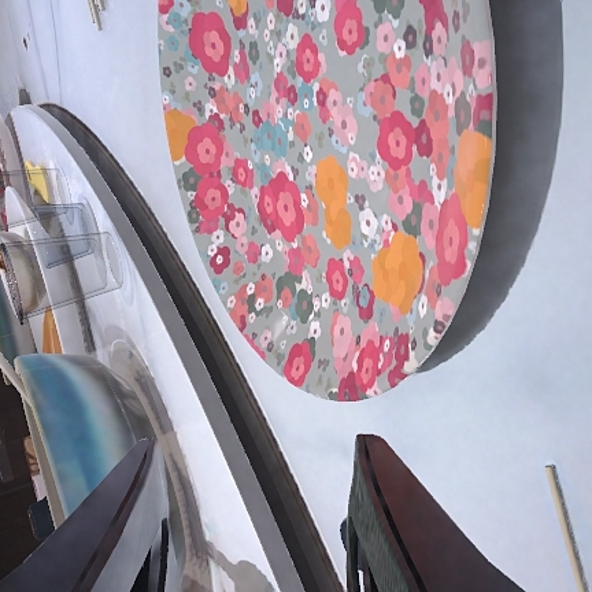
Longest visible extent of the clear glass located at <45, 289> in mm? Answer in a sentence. In the real world, the longest dimension of the clear glass located at <45, 289> is about 87 mm.
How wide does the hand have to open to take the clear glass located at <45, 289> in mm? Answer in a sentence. Side to side, the width of the clear glass located at <45, 289> is about 46 mm.
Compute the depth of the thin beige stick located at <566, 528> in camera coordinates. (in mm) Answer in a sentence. Looking through the camera, the thin beige stick located at <566, 528> is about 171 mm away.
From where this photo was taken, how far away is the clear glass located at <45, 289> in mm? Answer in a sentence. Looking through the camera, the clear glass located at <45, 289> is about 411 mm away.
